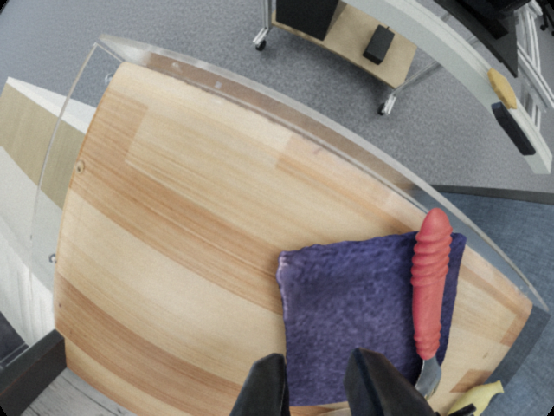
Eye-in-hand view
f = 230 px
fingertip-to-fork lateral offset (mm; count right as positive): 49
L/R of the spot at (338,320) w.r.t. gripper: right
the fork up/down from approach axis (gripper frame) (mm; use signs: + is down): -35
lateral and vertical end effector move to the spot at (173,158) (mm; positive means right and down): -63, -83
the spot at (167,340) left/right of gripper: left
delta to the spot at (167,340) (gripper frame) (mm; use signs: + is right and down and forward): -78, 16, 31
